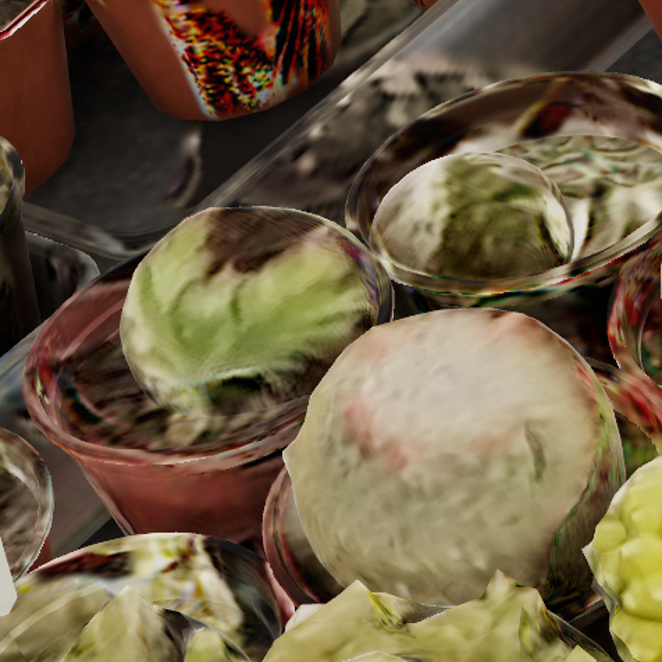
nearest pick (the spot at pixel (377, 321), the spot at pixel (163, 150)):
The spot at pixel (377, 321).
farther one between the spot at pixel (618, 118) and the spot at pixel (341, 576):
The spot at pixel (618, 118).
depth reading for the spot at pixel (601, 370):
673 millimeters.
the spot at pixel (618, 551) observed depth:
580 millimeters.
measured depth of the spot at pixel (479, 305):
712 millimeters.
